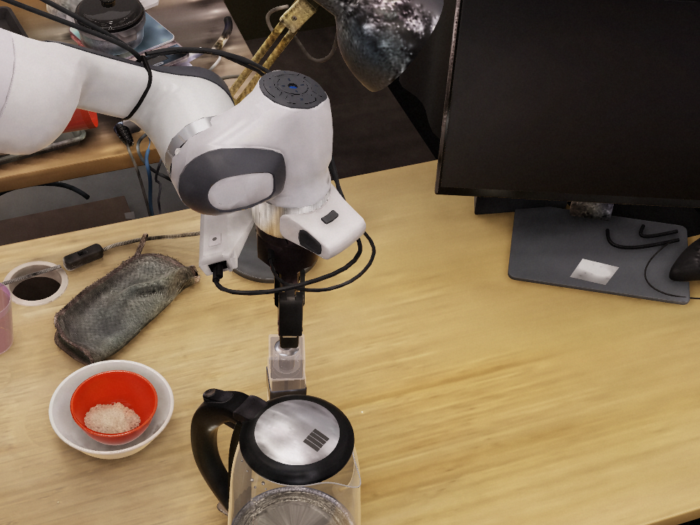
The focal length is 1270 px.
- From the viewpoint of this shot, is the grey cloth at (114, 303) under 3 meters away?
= yes
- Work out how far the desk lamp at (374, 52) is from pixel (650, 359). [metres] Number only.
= 0.61
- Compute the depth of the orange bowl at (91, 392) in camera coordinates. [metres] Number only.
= 1.65
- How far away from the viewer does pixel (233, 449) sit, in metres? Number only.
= 1.42
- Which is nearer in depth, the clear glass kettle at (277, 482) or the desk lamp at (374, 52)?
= clear glass kettle
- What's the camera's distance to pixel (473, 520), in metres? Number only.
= 1.58
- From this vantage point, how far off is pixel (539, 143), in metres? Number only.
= 1.77
